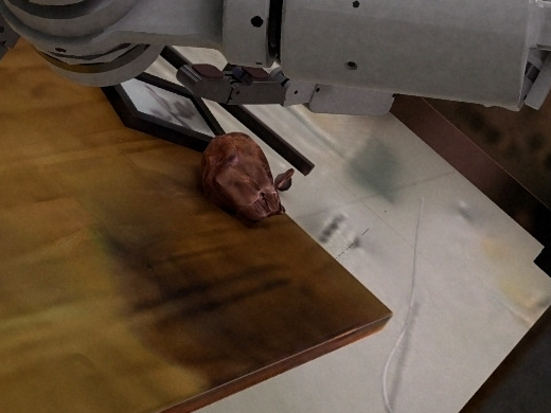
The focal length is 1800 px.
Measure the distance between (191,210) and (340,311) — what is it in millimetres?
184

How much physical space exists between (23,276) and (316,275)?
1.514 ft

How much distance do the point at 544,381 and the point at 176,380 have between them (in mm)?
309

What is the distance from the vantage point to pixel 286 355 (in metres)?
1.659

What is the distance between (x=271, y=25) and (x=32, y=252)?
1.978 feet

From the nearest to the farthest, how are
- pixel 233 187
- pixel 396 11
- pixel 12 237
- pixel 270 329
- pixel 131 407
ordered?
pixel 396 11 → pixel 131 407 → pixel 12 237 → pixel 270 329 → pixel 233 187

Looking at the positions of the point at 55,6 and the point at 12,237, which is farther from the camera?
the point at 12,237

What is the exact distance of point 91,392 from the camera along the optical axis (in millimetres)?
1388

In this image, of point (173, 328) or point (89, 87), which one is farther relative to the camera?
point (89, 87)

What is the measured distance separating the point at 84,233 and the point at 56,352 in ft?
0.716

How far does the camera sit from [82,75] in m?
1.044

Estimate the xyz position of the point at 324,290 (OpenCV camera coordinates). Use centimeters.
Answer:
(5.0, 8.6, 184.0)

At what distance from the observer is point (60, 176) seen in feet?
5.479

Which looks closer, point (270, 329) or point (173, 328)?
point (173, 328)

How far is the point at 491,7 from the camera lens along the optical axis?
3.027 feet

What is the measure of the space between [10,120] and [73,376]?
1.275ft

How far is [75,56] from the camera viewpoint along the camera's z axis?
3.322 feet

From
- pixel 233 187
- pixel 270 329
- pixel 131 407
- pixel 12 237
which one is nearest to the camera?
pixel 131 407

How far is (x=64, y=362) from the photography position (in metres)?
1.398

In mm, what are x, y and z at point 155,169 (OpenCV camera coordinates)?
(-122, -37, 1821)

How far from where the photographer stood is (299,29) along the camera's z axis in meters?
0.940

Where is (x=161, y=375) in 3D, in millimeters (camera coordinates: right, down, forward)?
(-94, 139, 1479)

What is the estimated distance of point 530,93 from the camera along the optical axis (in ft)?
5.986
